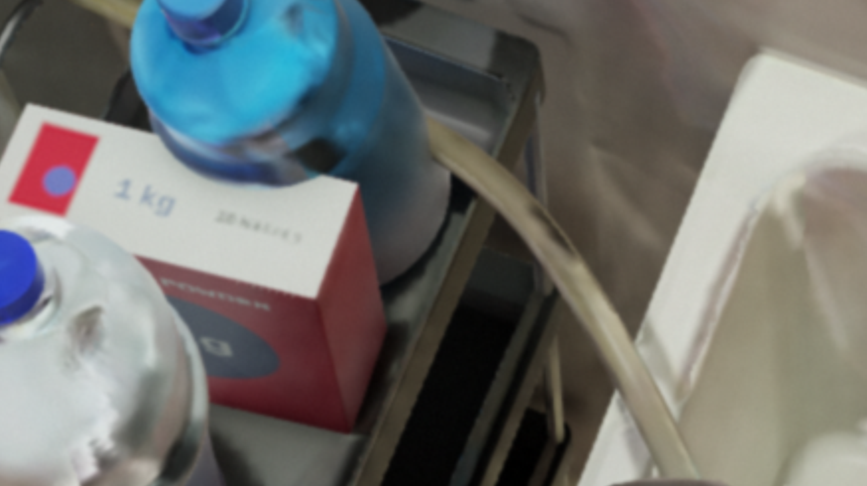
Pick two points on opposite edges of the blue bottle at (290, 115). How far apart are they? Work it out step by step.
Real size: about 8.6 cm
Opposite edges: (236, 188), (369, 12)
Apparent size = sqrt((369 - 236)^2 + (188 - 12)^2) = 221 px
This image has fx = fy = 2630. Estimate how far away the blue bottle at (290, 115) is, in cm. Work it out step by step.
Depth = focal length * real size / apparent size = 2630 * 8.6 / 221 = 102.3 cm
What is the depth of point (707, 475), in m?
1.154
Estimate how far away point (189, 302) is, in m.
1.028
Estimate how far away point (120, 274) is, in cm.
90.3
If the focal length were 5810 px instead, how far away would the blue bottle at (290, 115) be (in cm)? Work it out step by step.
Depth = focal length * real size / apparent size = 5810 * 8.6 / 221 = 226.1 cm
